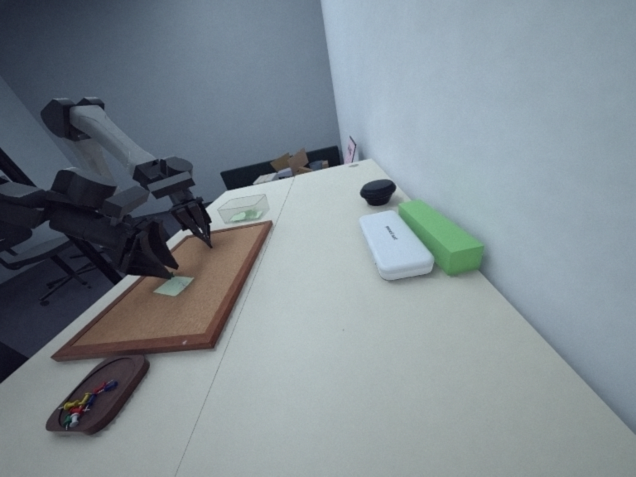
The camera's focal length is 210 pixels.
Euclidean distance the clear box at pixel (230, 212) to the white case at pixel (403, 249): 56.5 cm
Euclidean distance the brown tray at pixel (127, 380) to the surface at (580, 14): 61.3 cm
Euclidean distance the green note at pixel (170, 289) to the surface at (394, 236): 48.0 cm
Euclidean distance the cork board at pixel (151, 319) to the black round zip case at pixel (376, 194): 55.9 cm
